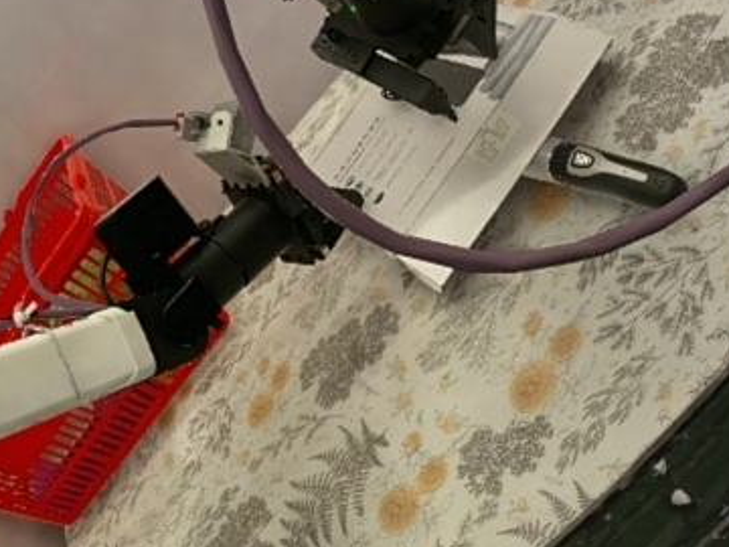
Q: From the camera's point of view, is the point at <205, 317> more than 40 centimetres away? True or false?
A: true
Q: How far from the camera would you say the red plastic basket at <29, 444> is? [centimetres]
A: 83.4 centimetres
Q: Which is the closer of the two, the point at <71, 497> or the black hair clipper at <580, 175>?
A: the black hair clipper at <580, 175>
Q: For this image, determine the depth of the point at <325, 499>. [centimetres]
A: 65.7 centimetres
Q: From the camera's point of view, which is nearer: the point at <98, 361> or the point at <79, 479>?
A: the point at <98, 361>
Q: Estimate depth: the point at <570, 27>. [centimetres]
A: 64.4 centimetres
